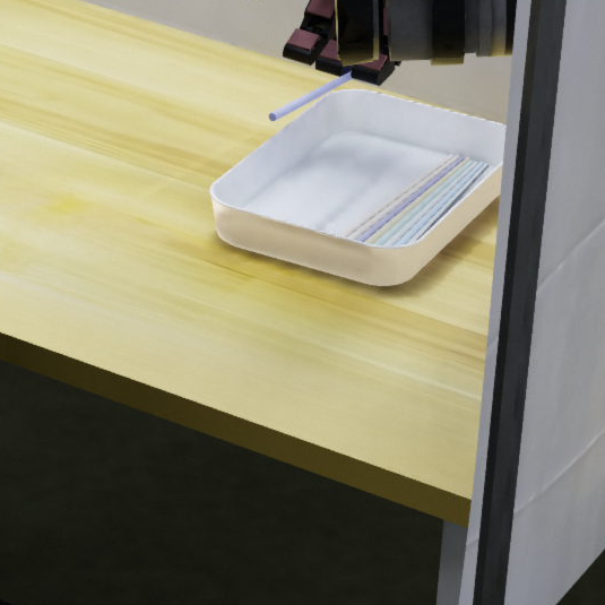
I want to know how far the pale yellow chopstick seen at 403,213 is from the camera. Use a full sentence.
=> The camera is separated from the pale yellow chopstick seen at 403,213 by 2.48 meters.
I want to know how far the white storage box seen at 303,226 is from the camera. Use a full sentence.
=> The camera is separated from the white storage box seen at 303,226 by 2.37 meters.
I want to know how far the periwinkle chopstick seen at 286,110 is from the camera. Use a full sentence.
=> The camera is separated from the periwinkle chopstick seen at 286,110 by 2.39 meters.
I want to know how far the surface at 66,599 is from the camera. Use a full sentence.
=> The camera is separated from the surface at 66,599 by 3.27 meters.
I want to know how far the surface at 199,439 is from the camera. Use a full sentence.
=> The camera is separated from the surface at 199,439 by 3.59 meters.
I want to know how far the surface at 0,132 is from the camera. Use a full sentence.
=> The camera is separated from the surface at 0,132 by 2.60 meters.
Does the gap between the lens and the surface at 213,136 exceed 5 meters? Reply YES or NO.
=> NO
